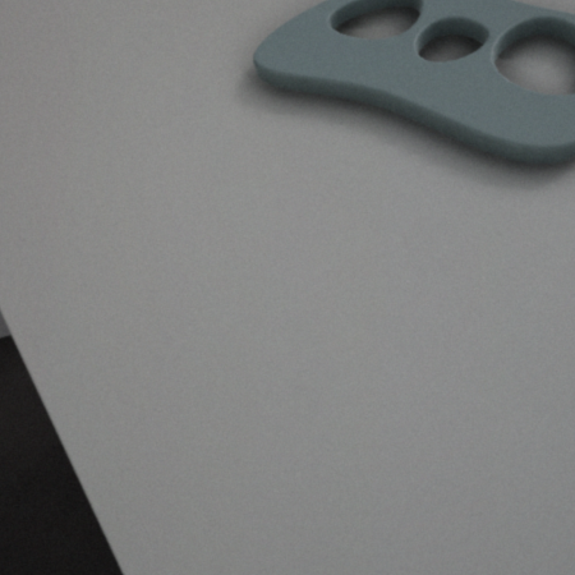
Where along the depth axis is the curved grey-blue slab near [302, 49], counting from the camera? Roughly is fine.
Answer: 0.24 m.
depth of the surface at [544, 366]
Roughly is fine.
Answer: 0.18 m.
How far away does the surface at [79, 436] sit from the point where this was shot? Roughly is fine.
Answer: 0.19 m.
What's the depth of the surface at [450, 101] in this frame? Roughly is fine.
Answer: 0.22 m.
